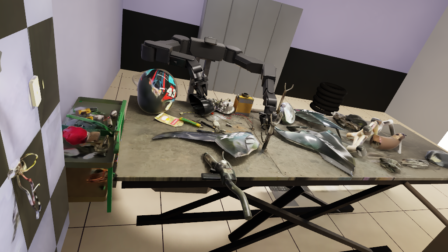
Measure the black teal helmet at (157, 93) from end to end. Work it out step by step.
Actual size: about 26.2 cm
Edge pixels: (151, 69), (162, 112)
Size in the image = sqrt((162 - 151)^2 + (112 - 69)^2) = 44 px
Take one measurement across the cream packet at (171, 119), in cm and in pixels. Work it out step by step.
Actual size: about 15.8 cm
Edge pixels: (157, 115), (183, 124)
Size in the image = sqrt((183 - 157)^2 + (124 - 115)^2) = 28 px
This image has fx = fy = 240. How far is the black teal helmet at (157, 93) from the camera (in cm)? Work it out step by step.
Depth = focal length * actual size / size in the image = 240 * 26.2 / 44 = 142.9 cm
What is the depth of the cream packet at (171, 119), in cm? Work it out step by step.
Depth = focal length * actual size / size in the image = 240 * 15.8 / 28 = 135.4 cm
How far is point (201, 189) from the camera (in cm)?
234.4
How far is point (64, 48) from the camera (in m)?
2.034
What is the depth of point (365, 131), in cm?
157.7
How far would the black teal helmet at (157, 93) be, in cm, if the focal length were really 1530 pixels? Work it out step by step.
Depth = focal length * actual size / size in the image = 1530 * 26.2 / 44 = 911.0 cm
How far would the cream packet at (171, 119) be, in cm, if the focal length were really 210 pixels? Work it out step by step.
Depth = focal length * actual size / size in the image = 210 * 15.8 / 28 = 118.5 cm
